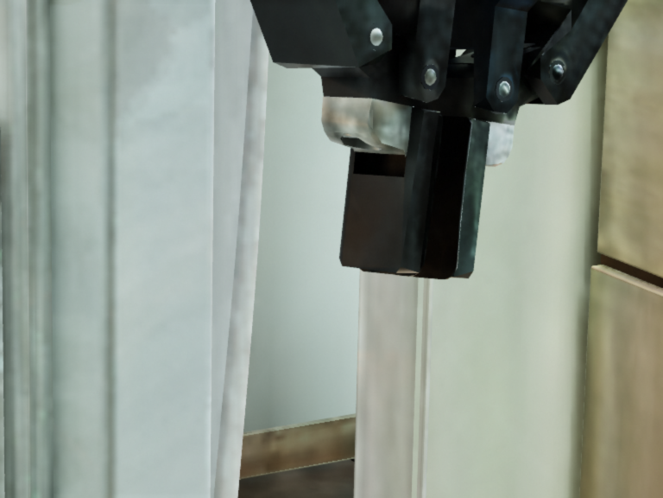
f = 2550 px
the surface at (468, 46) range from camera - 0.58 meters.
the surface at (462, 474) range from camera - 1.81 meters.
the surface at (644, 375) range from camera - 1.76 meters.
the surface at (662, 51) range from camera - 1.71 meters.
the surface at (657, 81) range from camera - 1.72 meters.
